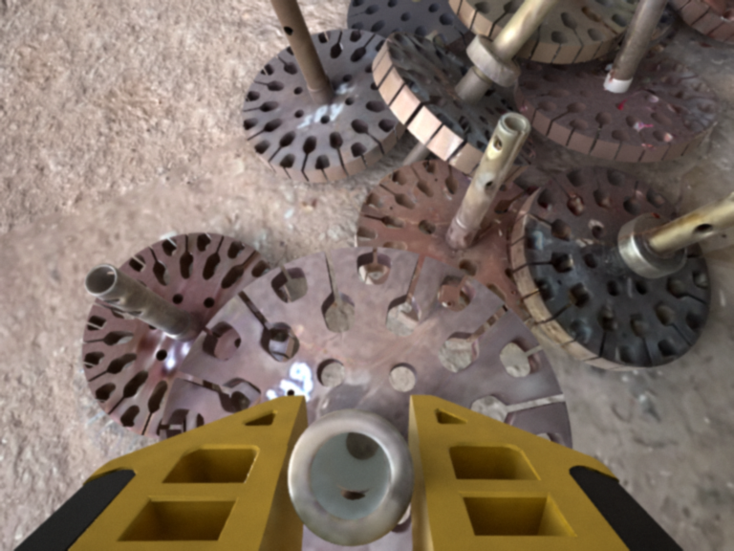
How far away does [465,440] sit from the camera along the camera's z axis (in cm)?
7.3

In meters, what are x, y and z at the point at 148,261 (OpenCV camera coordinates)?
(-0.152, -0.010, 0.331)

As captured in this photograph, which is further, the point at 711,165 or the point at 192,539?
the point at 711,165

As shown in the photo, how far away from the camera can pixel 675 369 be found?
12.43 inches

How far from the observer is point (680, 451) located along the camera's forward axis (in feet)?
0.980

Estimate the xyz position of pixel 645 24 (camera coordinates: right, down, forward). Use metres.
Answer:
(0.183, -0.165, 0.313)

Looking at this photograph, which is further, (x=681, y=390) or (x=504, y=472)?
(x=681, y=390)

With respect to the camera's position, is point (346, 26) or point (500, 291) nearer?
point (500, 291)

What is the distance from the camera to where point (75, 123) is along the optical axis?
422 mm

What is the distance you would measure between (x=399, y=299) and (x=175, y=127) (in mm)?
325

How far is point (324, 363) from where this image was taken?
0.174 metres

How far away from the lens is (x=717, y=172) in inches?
14.33

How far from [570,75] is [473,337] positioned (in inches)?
8.85

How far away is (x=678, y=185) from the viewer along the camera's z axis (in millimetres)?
362

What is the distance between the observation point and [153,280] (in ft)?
1.069

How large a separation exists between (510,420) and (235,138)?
0.334 metres

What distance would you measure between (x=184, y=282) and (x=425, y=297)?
209 millimetres
